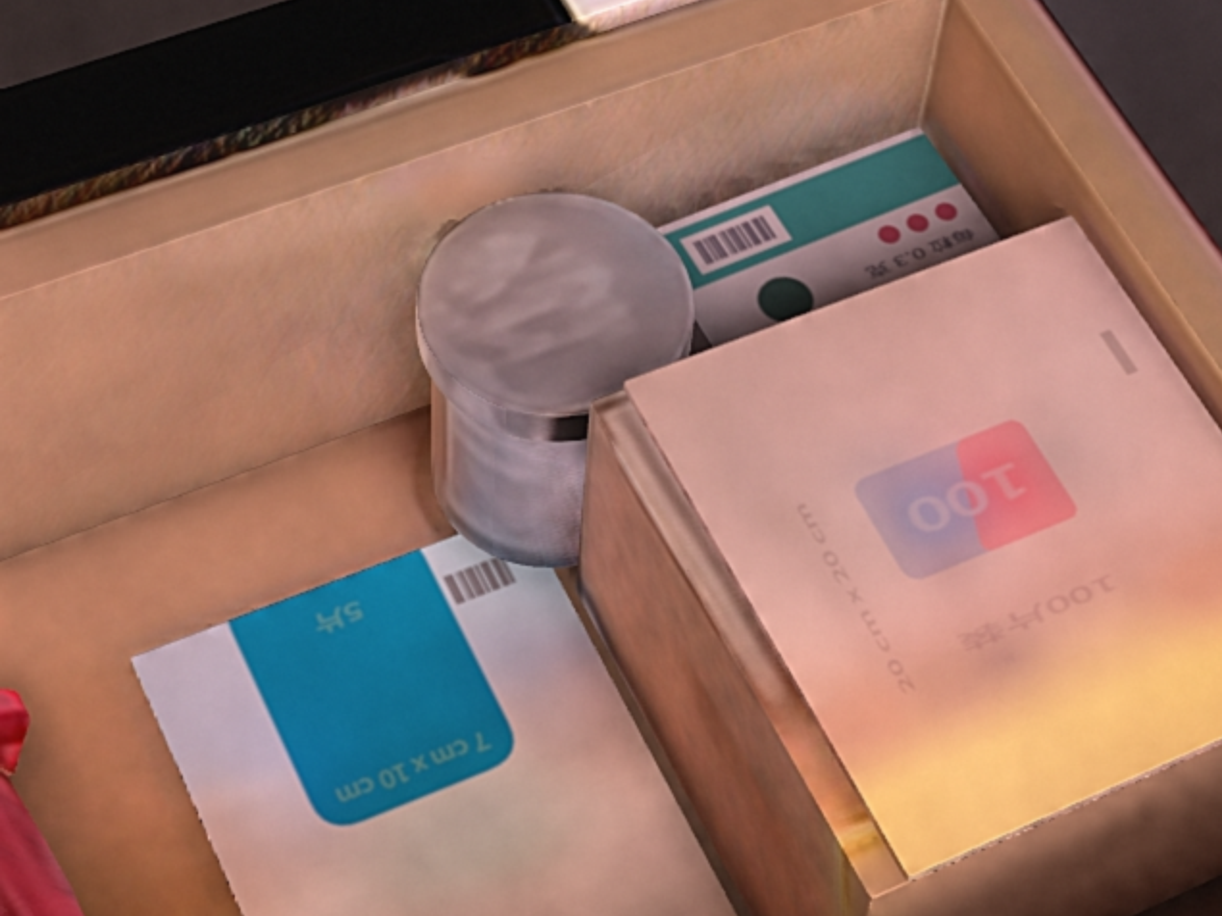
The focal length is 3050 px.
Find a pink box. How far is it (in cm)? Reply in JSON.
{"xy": [993, 634], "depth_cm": 63.6}
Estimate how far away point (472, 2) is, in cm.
69.5
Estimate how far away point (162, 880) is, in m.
0.68
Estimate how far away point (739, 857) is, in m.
0.68
